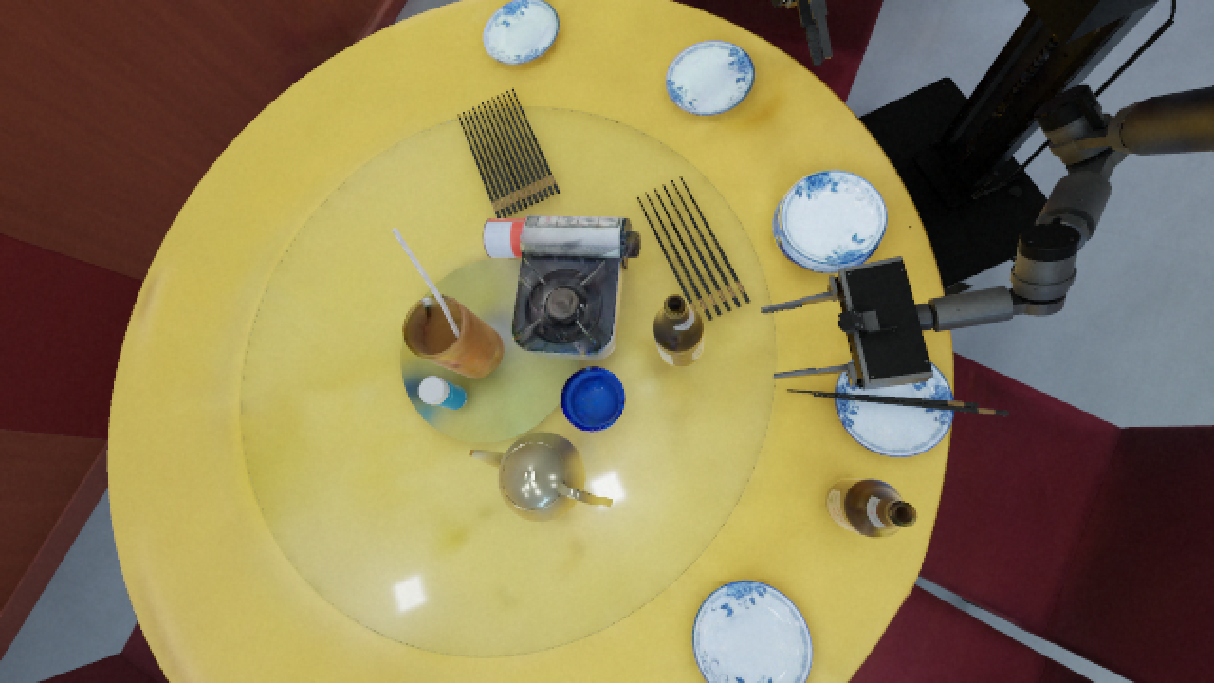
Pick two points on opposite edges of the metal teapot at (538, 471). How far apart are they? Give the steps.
Physical size ~ 12.7 cm
Opposite edges: (528, 434), (552, 519)
Size in pixels = sqrt((552 - 528)**2 + (519 - 434)**2) = 88 px
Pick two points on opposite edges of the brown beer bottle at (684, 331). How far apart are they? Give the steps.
Physical size ~ 7.1 cm
Opposite edges: (652, 331), (703, 331)
Size in pixels = 703 - 652 = 51 px
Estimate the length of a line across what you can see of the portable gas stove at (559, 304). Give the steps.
Physical size ~ 23.6 cm
Opposite edges: (559, 358), (561, 216)
Size in pixels = sqrt((561 - 559)**2 + (358 - 216)**2) = 142 px
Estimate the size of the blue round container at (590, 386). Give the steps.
Physical size ~ 10.2 cm
Opposite edges: (593, 366), (593, 432)
Size in pixels = 432 - 366 = 66 px
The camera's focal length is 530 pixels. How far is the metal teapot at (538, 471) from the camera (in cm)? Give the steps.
Distance from the camera = focal length * physical size / size in pixels = 530 * 12.7 / 88 = 76.5 cm
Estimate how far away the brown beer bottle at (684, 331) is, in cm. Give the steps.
Distance from the camera = focal length * physical size / size in pixels = 530 * 7.1 / 51 = 73.8 cm
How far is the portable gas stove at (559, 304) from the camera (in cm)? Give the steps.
Distance from the camera = focal length * physical size / size in pixels = 530 * 23.6 / 142 = 88.1 cm
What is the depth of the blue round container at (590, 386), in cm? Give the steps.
Distance from the camera = focal length * physical size / size in pixels = 530 * 10.2 / 66 = 81.9 cm
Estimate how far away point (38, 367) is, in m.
1.245
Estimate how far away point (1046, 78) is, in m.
0.987
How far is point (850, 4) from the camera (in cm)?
121.8
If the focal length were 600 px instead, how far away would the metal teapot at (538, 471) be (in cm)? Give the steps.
Distance from the camera = focal length * physical size / size in pixels = 600 * 12.7 / 88 = 86.6 cm
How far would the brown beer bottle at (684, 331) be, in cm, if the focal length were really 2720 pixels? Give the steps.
Distance from the camera = focal length * physical size / size in pixels = 2720 * 7.1 / 51 = 378.7 cm
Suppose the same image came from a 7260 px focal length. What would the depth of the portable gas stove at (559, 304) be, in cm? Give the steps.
Distance from the camera = focal length * physical size / size in pixels = 7260 * 23.6 / 142 = 1206.6 cm
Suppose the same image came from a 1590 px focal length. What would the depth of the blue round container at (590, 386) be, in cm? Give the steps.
Distance from the camera = focal length * physical size / size in pixels = 1590 * 10.2 / 66 = 245.7 cm
